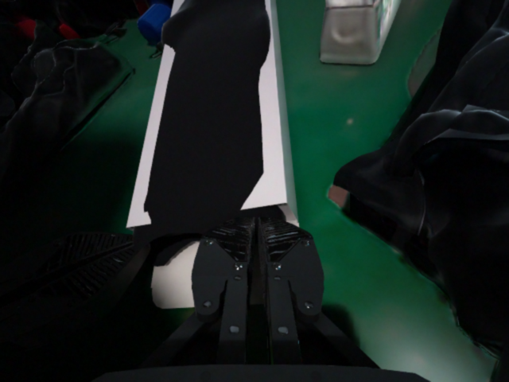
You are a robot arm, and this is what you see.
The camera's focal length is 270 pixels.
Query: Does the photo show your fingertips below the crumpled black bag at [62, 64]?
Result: yes
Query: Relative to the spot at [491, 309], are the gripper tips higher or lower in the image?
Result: higher
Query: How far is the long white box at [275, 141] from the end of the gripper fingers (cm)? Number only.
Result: 5.7
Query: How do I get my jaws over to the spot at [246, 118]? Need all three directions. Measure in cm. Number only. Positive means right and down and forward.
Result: (-0.8, -6.5, 4.4)
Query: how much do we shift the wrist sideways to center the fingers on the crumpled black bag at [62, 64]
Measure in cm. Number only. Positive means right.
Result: -24.6
